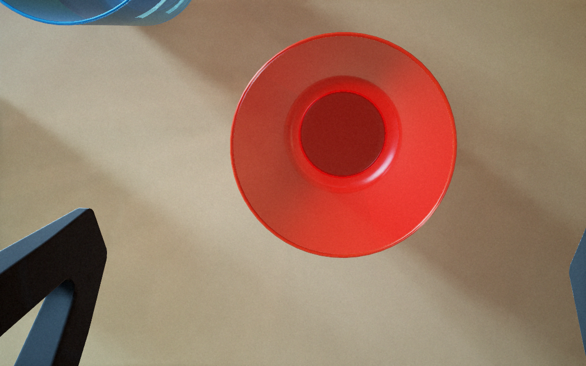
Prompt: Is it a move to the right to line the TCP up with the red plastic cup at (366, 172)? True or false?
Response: true

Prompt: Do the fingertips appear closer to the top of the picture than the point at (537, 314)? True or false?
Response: true

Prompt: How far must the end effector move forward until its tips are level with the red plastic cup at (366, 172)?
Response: 0.133 m

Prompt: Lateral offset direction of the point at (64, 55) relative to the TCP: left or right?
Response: left

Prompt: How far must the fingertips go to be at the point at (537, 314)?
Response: 0.204 m

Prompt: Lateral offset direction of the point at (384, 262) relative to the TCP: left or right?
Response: right

